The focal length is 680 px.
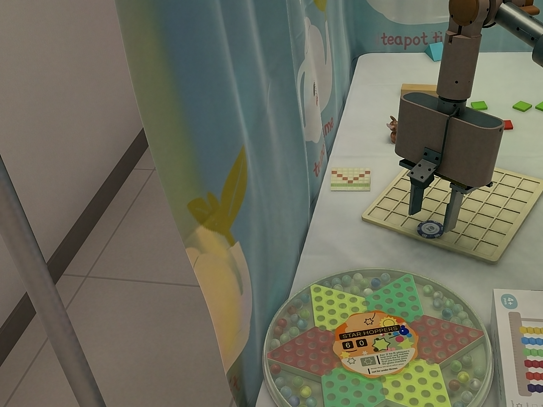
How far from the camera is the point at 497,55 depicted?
1.461 meters

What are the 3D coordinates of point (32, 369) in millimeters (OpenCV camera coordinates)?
(-664, 462, 1877)

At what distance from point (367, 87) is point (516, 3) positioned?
1.984ft

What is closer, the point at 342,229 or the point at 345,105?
the point at 342,229

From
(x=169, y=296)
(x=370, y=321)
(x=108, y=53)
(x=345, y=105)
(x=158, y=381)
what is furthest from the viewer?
(x=108, y=53)

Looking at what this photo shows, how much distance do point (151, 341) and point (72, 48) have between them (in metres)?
0.987

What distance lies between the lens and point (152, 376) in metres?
1.810

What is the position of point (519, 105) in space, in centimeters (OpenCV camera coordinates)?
(46.9, -18.5, 127.8)

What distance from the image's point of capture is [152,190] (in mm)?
2512

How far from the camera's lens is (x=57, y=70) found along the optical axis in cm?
211.9

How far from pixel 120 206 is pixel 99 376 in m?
0.776

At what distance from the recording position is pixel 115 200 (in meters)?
2.484

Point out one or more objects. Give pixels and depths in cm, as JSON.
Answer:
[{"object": "pattern card", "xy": [350, 179], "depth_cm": 115.6}]

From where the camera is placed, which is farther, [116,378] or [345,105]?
[116,378]

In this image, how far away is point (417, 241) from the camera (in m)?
1.014

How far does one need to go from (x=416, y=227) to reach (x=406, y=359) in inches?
10.53

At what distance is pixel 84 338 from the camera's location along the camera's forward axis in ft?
6.401

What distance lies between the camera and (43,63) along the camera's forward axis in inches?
80.47
